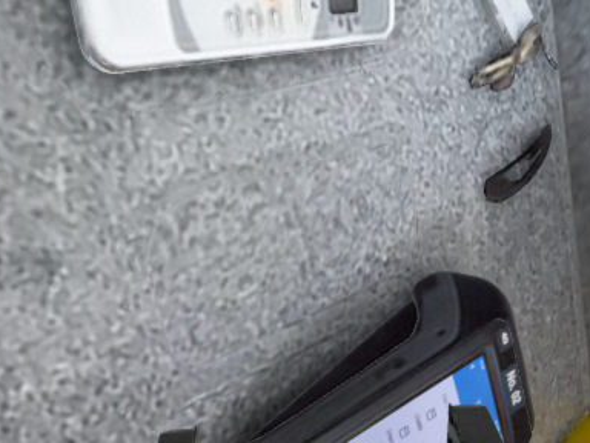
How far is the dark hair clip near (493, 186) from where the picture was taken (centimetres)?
approx. 38.2 centimetres

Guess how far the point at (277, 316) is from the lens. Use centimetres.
approx. 29.9 centimetres

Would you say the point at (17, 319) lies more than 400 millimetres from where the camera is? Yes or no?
no

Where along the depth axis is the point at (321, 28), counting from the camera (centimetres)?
approx. 27.2 centimetres

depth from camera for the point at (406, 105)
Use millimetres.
approx. 334 millimetres

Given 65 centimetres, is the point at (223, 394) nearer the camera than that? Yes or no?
yes

